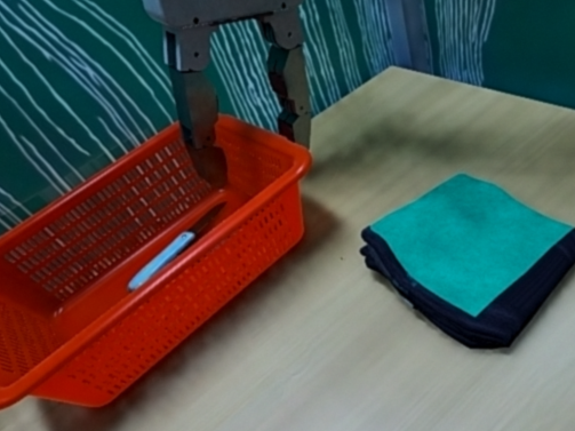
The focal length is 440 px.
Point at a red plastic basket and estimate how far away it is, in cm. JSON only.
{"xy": [37, 348], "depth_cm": 45.1}
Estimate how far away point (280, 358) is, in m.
0.41
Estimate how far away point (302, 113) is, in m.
0.53
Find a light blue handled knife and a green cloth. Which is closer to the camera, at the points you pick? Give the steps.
Light blue handled knife: at (183, 242), depth ≈ 54.6 cm
Green cloth: at (492, 288), depth ≈ 36.6 cm
Compare the depths: 36.6 < 54.6
Closer: green cloth
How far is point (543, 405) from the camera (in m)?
0.32
